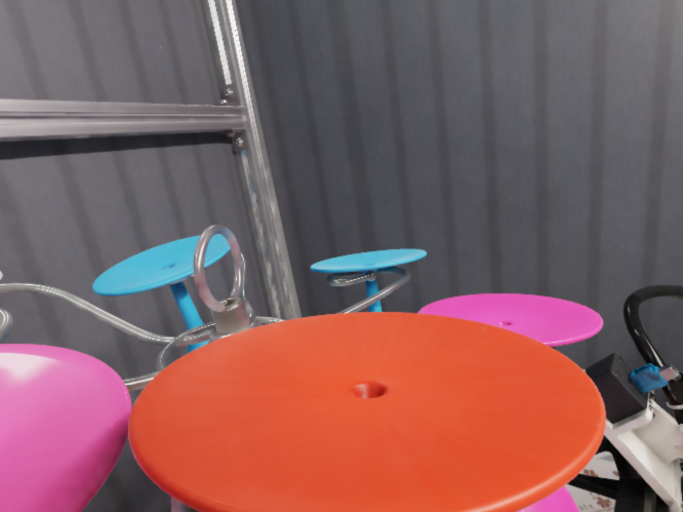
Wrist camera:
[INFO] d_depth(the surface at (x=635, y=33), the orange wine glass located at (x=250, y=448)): 34.9 cm
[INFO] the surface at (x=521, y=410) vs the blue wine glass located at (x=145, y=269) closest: The surface at (x=521, y=410)
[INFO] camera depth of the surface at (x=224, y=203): 60.9 cm
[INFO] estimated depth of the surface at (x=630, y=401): 23.7 cm
